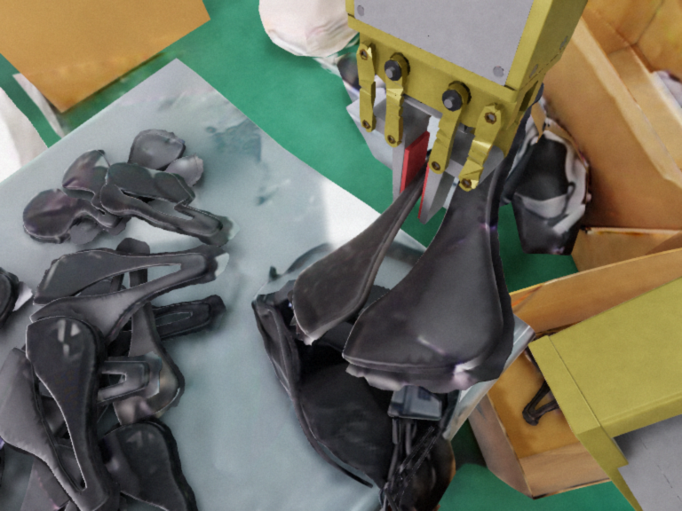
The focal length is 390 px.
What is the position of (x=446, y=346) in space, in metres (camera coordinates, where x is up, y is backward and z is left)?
(-0.041, -0.177, -0.047)

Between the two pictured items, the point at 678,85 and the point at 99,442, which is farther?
the point at 678,85

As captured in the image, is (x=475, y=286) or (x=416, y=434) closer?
(x=475, y=286)

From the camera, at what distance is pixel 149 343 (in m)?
0.505

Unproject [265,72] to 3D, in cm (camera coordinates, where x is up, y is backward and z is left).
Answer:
(89.2, -191.1, 36.5)

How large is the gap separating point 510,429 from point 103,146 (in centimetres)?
121.1

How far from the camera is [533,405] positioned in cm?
110.3

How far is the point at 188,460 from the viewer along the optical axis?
1.542 ft

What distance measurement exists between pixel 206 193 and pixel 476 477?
3.346 feet

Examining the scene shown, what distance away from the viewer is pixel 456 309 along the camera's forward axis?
187mm

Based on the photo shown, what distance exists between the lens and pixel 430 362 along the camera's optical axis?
0.574ft

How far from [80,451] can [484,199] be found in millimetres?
481

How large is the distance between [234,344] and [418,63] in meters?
0.437

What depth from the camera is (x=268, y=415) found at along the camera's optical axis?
479 mm

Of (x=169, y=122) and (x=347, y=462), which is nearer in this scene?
(x=347, y=462)

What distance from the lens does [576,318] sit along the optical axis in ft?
3.688

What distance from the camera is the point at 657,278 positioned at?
0.889m
